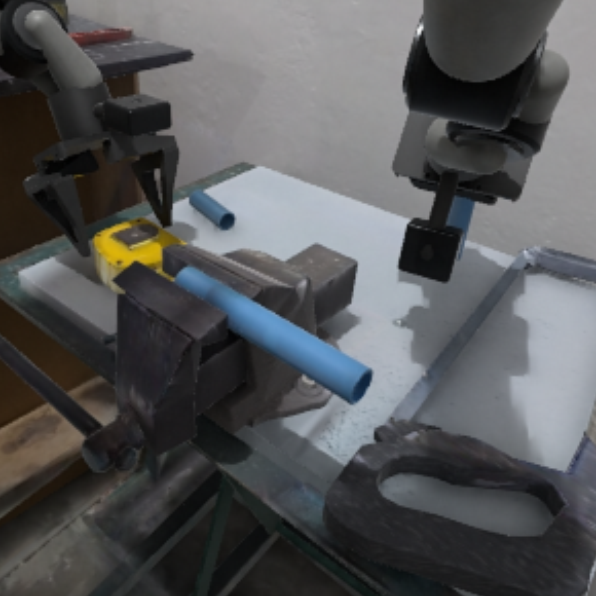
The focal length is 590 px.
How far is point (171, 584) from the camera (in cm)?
109.6
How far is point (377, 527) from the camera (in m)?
0.335
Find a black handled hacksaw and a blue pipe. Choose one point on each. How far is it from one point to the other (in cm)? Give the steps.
Black handled hacksaw: pixel (523, 570), depth ~ 31.4 cm
Blue pipe: pixel (266, 323), depth ~ 32.5 cm
Offset across the image ~ 18.9 cm
Depth offset = 32.5 - 31.4 = 1.1 cm
Distance = sqrt(offset across the image**2 + depth offset**2) = sqrt(18.9**2 + 1.1**2) = 18.9 cm
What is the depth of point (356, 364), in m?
0.298
